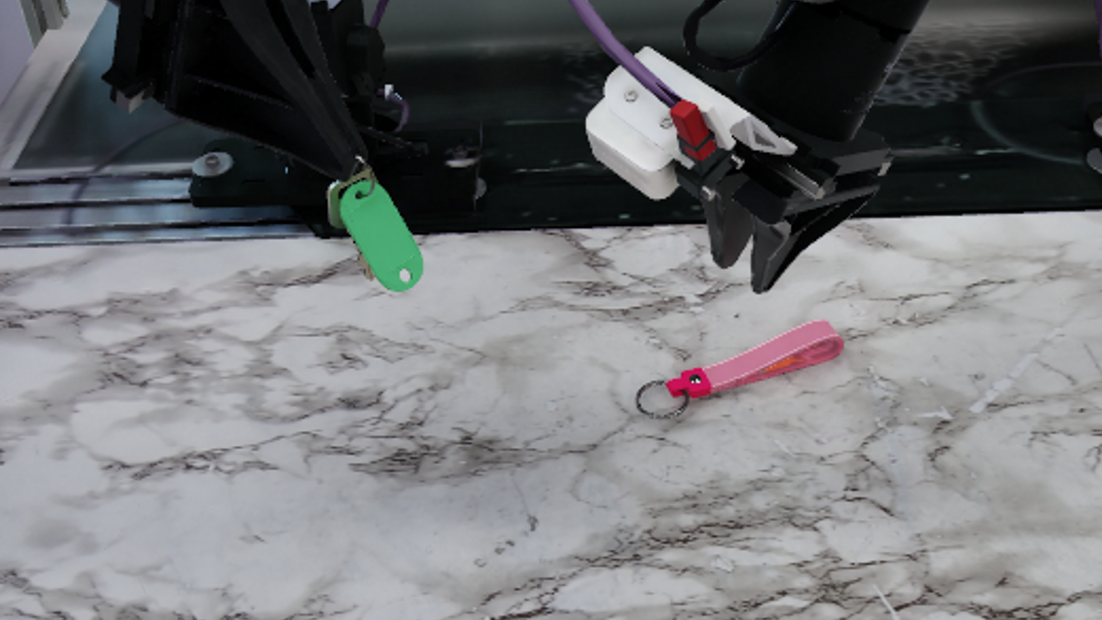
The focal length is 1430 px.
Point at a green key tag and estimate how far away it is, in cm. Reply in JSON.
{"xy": [392, 246], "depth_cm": 58.7}
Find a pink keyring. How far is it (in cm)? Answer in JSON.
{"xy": [809, 352], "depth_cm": 82.5}
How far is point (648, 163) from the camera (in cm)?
56.5
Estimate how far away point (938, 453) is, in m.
0.755
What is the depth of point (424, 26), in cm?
119.5
